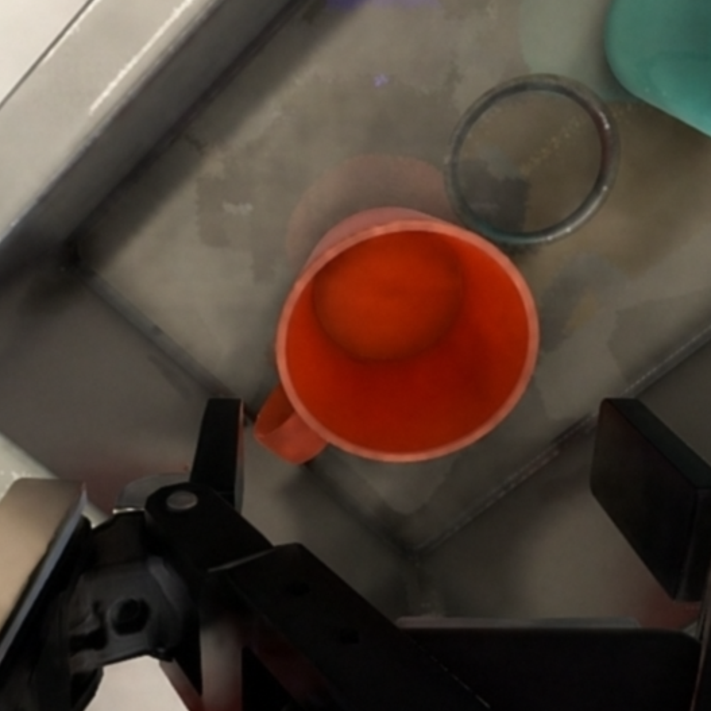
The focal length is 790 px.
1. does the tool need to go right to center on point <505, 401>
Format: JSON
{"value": true}
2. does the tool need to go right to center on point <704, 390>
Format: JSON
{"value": true}
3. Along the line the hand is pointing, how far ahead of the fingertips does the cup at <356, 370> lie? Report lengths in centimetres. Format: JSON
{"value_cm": 4.4}
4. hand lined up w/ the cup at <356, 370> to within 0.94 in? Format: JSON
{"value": true}
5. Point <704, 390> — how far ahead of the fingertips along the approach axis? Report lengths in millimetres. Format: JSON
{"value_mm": 37}
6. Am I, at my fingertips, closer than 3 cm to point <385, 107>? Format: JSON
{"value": false}
